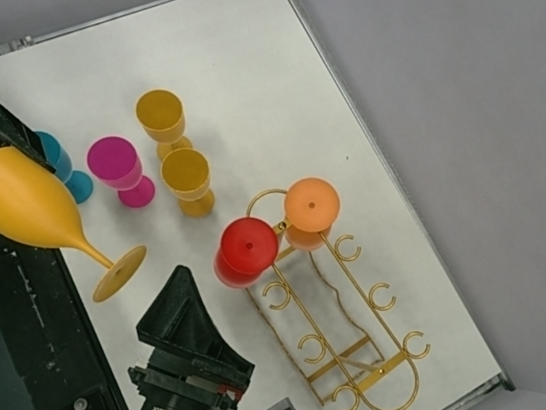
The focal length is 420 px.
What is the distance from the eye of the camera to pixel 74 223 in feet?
1.488

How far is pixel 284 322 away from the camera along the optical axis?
0.847m

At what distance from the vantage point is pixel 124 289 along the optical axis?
0.852 metres

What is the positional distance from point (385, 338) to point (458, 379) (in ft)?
0.578

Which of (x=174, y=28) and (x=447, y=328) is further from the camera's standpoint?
(x=174, y=28)

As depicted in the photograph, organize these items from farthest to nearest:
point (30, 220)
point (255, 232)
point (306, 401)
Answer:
point (306, 401) → point (255, 232) → point (30, 220)

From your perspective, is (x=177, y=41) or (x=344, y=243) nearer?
(x=344, y=243)

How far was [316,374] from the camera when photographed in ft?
2.534

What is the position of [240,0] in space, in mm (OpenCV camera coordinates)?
(-72, -491, 1082)

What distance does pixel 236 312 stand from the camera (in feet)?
2.783

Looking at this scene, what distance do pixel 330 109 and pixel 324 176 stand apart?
170mm

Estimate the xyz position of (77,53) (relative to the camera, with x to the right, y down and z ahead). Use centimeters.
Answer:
(-42.6, -33.0, 100.9)

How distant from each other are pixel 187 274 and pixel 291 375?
0.519 m

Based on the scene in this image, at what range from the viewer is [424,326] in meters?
0.857

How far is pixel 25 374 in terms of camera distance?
2.618 feet

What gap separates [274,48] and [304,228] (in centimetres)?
63.2

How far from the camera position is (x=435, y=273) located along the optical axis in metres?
0.895
